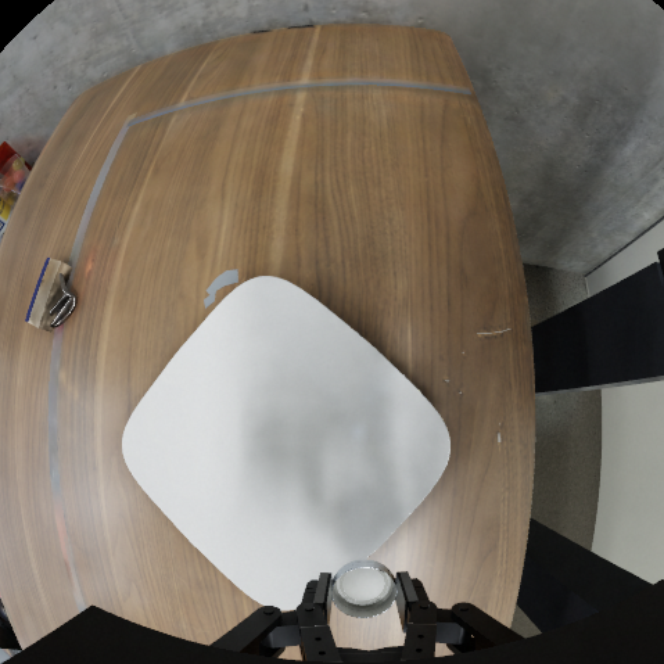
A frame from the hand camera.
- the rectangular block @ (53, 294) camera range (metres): 0.241
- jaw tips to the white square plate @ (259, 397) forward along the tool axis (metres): 0.063
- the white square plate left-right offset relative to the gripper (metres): 0.077 left
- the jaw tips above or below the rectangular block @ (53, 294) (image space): below
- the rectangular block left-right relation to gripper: left
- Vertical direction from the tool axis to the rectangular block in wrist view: up
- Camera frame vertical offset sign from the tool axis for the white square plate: up
